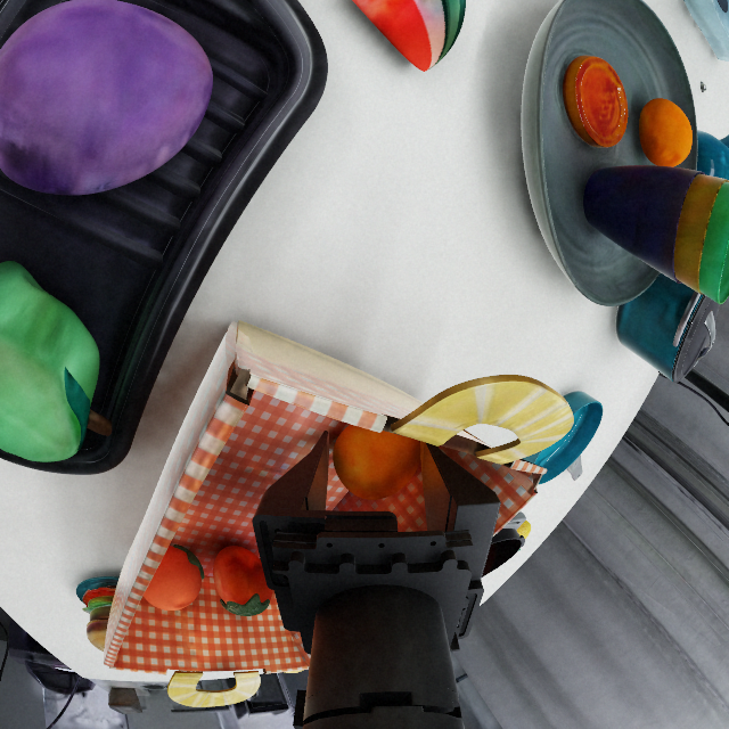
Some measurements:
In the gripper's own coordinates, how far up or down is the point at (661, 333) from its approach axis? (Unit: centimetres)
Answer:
The gripper's vertical error to the point at (661, 333), expressed in its own frame, is 6.4 cm up.
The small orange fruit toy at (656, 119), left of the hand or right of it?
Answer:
Aligning the TCP with the small orange fruit toy at (656, 119) requires a shift to the right.
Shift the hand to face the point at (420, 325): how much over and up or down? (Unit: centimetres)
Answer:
Along its own axes, the gripper should go toward the point at (420, 325) by 2.8 cm right and 6.8 cm up.
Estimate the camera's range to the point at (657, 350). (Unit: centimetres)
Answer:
The point at (657, 350) lies at roughly 26.1 cm from the camera.
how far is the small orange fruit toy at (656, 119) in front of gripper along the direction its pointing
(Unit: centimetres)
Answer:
Projected onto the approach axis, the distance from the fingertips to the small orange fruit toy at (656, 119) comes to 1.1 cm.
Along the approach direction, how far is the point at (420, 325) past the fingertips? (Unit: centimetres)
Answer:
Depth-wise, along the approach, the point at (420, 325) lies in front of the fingers by 1.7 cm.
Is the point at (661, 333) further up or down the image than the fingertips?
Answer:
In the image, the point at (661, 333) appears further up.
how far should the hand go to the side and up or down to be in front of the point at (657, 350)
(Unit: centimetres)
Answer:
Getting the TCP in line with the point at (657, 350) takes 26.8 cm right and 4.7 cm up.
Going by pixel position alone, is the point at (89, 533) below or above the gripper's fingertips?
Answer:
The point at (89, 533) appears below the gripper's fingertips in the photo.
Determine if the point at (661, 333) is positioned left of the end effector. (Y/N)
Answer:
N
